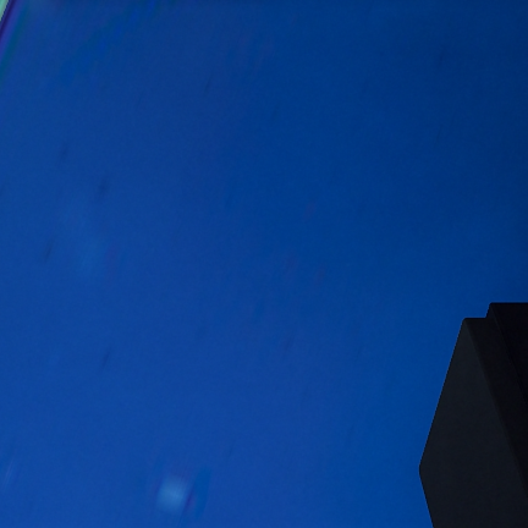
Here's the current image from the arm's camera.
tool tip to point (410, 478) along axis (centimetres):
4.4
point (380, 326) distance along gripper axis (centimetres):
6.5
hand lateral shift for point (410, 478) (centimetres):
right by 5.5
